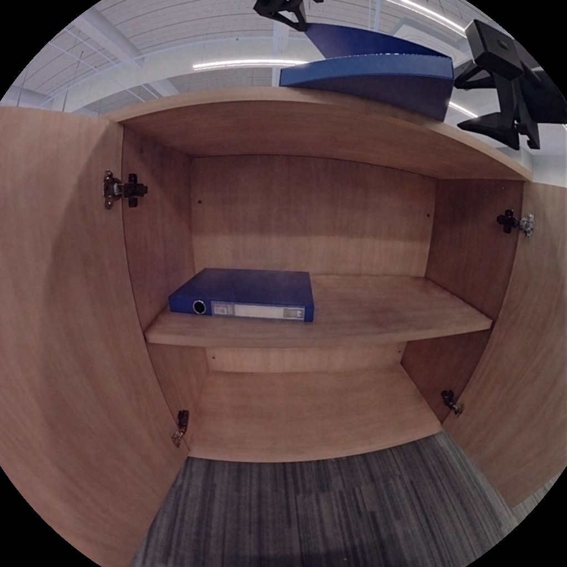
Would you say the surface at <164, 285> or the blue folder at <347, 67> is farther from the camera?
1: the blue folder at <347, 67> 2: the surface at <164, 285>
2: the surface at <164, 285>
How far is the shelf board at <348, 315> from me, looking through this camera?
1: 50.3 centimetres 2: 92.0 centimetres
1: 50.3 centimetres
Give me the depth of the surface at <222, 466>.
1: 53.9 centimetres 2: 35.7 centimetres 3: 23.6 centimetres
1: 53.9 centimetres
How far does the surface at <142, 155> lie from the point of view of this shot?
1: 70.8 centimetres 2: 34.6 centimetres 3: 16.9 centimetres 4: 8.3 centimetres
2: 34.6 centimetres
